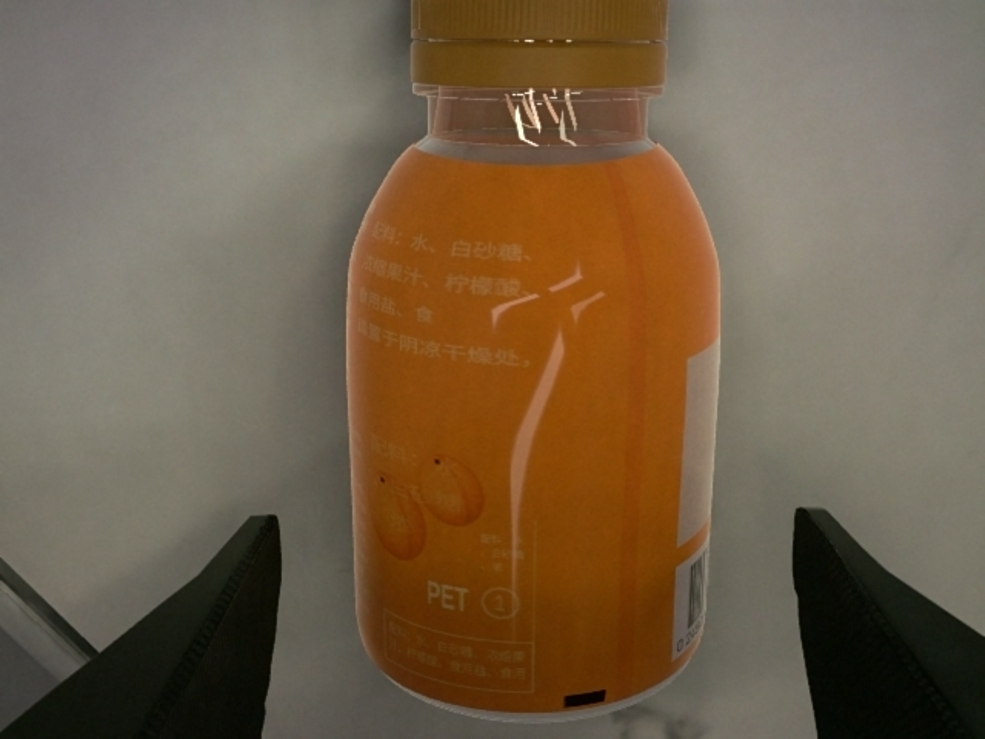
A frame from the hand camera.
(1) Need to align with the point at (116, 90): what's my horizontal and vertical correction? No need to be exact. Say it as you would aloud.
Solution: three inches to the left, then three inches up
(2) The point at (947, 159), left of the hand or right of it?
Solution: right
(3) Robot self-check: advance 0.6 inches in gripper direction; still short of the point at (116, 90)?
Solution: yes
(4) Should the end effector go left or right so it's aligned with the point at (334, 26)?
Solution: left
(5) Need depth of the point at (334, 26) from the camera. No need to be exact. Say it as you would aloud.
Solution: eight inches
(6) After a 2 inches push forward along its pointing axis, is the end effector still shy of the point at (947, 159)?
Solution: no
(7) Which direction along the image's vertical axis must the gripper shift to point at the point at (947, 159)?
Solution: up
